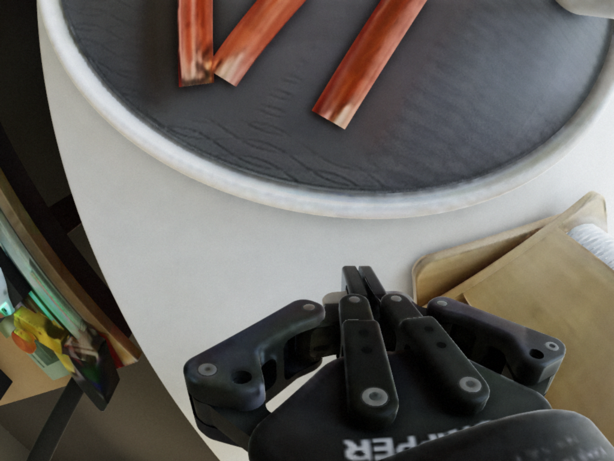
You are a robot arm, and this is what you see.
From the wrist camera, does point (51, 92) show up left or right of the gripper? left
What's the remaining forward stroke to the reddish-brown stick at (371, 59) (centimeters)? 1.6 centimeters
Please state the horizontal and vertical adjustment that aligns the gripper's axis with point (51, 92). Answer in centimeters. 22.0 centimeters left; 12.7 centimeters up
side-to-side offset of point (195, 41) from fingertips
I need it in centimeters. 8.6 centimeters left
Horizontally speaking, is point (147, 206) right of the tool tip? no
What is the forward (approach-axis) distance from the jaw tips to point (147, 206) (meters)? 0.059 meters
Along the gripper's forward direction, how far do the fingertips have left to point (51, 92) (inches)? 1.7 inches
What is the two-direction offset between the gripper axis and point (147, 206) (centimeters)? 14.3 centimeters left; 3.1 centimeters up
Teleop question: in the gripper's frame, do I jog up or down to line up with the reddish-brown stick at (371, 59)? up
